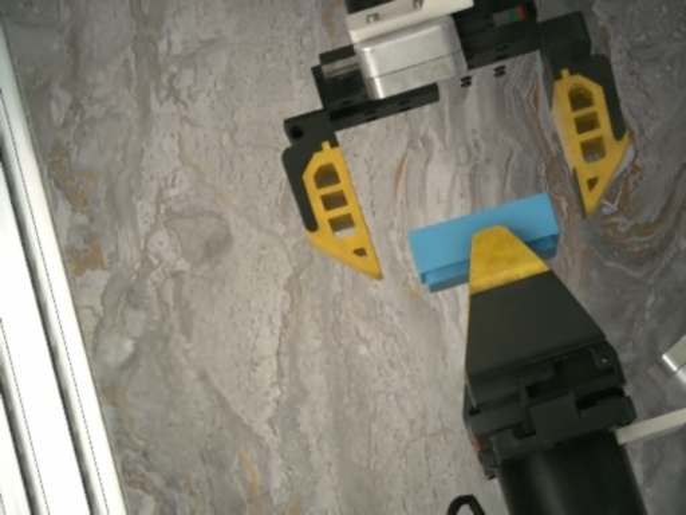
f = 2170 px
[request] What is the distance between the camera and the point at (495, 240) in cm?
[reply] Along the camera's viewing axis, the point at (495, 240) is 93.0cm out.
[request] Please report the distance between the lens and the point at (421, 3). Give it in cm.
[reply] The camera sees the point at (421, 3) at a depth of 88.7cm.
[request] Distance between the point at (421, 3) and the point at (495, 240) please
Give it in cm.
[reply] The Euclidean distance from the point at (421, 3) to the point at (495, 240) measures 11.1cm.
